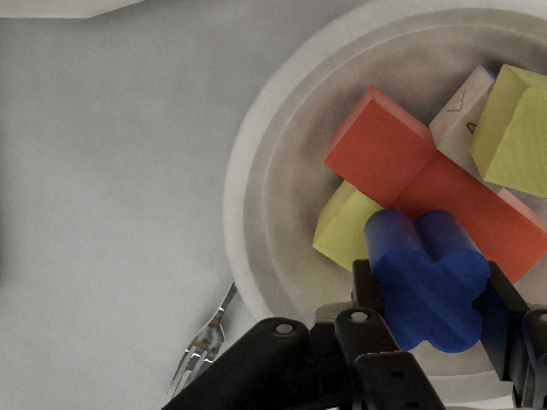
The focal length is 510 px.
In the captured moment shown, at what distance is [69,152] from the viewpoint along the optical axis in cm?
24.6

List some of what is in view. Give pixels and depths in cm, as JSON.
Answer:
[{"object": "wooden letter block", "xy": [458, 119], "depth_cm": 17.2}, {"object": "metal fork", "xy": [211, 343], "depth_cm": 26.4}, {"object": "red cube", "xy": [387, 165], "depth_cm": 18.1}, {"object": "blue block", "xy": [441, 282], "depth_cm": 14.9}]

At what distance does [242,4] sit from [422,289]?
135 mm

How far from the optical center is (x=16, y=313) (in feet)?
0.931

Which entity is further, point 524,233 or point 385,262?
point 524,233

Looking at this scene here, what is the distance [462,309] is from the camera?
0.151 m

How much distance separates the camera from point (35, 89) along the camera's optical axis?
0.238m

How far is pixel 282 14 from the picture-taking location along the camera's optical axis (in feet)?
0.684

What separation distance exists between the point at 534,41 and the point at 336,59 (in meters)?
0.067

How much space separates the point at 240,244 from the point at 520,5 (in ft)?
0.372

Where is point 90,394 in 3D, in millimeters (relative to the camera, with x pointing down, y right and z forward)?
(107, -102, 295)

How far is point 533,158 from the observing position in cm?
14.2

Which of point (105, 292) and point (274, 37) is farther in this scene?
point (105, 292)

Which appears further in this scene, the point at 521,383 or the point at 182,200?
the point at 182,200

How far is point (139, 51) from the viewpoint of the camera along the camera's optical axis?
224 millimetres

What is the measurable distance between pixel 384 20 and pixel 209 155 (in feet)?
0.367

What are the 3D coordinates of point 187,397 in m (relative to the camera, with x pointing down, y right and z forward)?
(0.036, -0.016, 0.097)

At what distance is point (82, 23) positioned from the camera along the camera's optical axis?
0.225m
